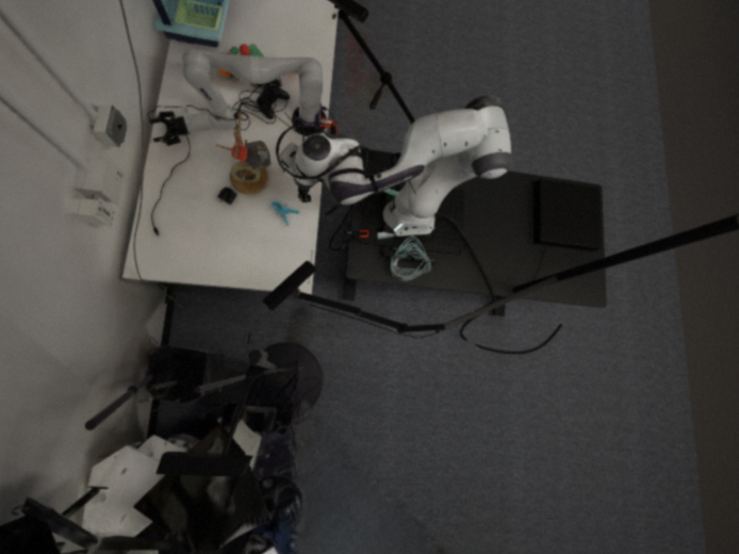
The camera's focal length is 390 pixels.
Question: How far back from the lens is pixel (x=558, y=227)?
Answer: 1.78 m

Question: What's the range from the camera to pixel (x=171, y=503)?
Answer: 1.26 m

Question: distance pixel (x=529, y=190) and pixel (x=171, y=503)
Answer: 1.91 m

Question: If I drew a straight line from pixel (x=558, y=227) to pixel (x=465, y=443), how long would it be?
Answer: 1.37 m

